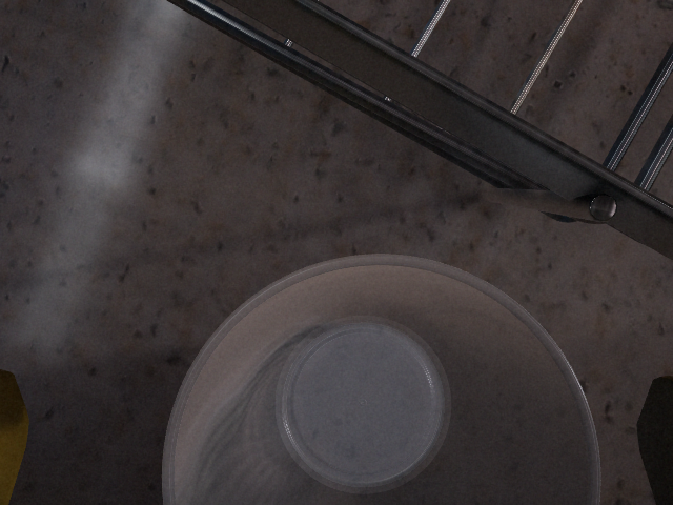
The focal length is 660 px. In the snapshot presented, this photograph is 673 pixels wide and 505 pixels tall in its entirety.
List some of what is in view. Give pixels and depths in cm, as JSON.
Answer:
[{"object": "silver wire dish rack", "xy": [485, 127], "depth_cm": 8.5}]

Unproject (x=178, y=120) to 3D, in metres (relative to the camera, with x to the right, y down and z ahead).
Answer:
(-0.047, -0.039, 0.197)

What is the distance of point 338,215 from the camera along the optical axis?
0.640 feet

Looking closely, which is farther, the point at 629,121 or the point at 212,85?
the point at 212,85

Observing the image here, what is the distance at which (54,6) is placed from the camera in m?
0.200

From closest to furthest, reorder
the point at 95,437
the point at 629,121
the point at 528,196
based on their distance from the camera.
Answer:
1. the point at 528,196
2. the point at 629,121
3. the point at 95,437

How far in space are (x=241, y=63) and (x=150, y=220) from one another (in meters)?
0.054

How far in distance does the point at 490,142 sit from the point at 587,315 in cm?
12.1

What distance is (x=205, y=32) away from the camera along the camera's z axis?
0.653 feet

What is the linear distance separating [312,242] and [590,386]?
0.297 feet

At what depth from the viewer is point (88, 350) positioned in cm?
19.2

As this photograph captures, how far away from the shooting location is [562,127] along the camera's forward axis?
19.7 cm

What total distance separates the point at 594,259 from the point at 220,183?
0.368 feet

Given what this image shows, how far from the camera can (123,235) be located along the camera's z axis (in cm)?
19.5

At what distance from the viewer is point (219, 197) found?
0.641 feet

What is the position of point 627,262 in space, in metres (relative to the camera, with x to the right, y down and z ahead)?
(0.085, 0.003, 0.194)

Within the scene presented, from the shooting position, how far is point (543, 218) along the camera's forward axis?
195 mm
